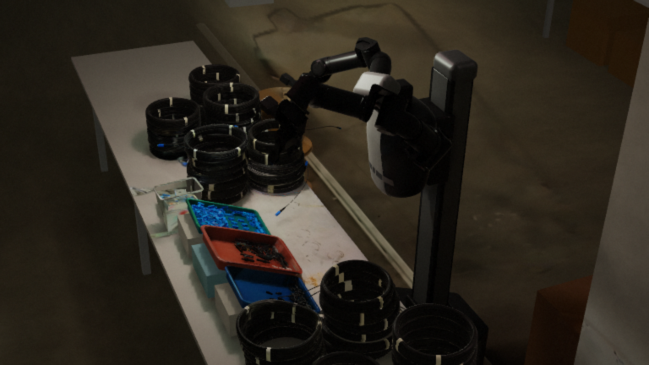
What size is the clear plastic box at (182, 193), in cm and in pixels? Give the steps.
True size ≈ 19.1 cm
Edges: (157, 200), (203, 189)
Size in the image = √((203 − 157)² + (200 − 189)²) = 47 px
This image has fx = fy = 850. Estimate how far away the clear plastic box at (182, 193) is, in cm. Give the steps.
Depth = focal length × true size ÷ size in the image = 850 × 19.1 ÷ 47 = 345.4 cm
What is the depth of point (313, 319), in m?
2.78
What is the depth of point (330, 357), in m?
2.66
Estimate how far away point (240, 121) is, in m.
3.87
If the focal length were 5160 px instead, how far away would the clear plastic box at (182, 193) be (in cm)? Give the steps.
Depth = focal length × true size ÷ size in the image = 5160 × 19.1 ÷ 47 = 2096.9 cm
